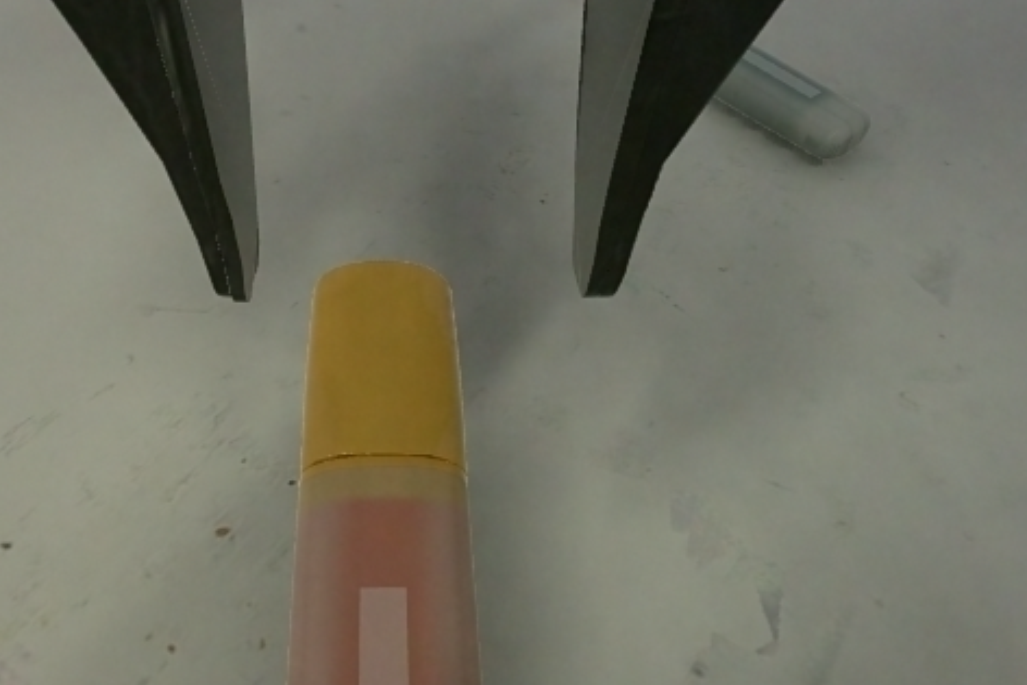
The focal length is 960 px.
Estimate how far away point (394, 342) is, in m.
0.143
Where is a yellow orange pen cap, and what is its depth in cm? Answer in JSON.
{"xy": [377, 314], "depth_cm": 14.7}
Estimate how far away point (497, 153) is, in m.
0.301
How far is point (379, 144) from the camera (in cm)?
30.1
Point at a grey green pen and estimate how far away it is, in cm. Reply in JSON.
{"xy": [840, 129], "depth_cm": 29.4}
